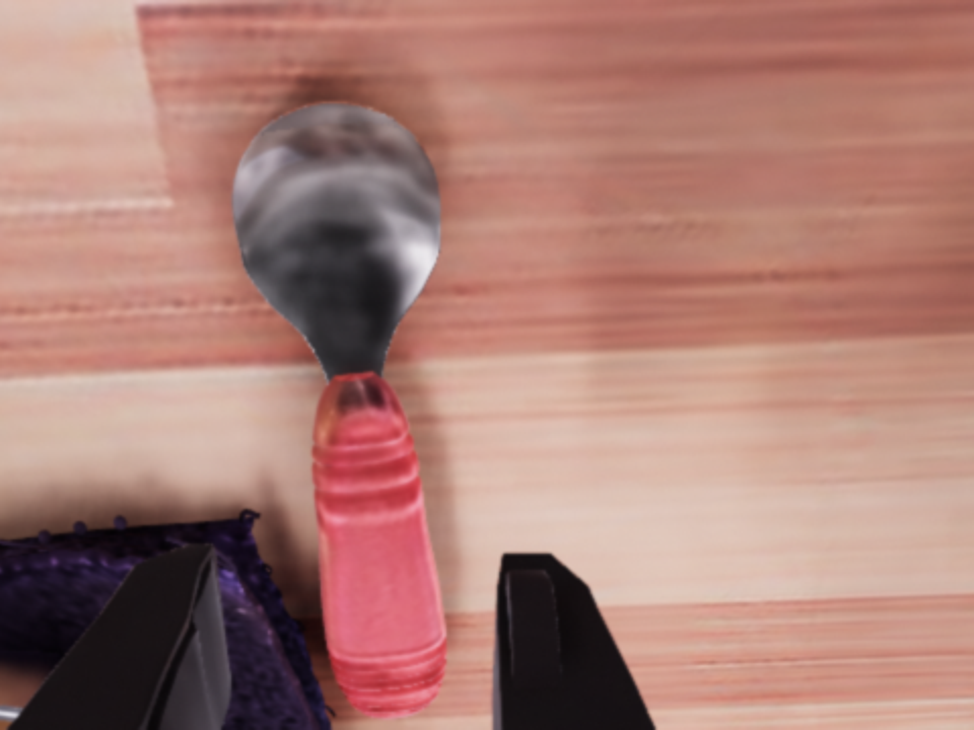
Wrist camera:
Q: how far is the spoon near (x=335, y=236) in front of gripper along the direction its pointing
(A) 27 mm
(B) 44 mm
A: (B)
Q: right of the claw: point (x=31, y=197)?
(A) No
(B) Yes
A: (A)
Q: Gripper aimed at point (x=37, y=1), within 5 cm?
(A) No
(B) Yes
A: (A)
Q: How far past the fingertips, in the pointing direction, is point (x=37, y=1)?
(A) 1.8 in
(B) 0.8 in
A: (A)
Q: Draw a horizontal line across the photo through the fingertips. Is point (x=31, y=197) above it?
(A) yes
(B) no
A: (A)
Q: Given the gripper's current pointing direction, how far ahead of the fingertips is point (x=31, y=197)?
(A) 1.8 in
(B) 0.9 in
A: (A)
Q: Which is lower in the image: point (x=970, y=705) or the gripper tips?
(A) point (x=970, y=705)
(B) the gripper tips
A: (A)
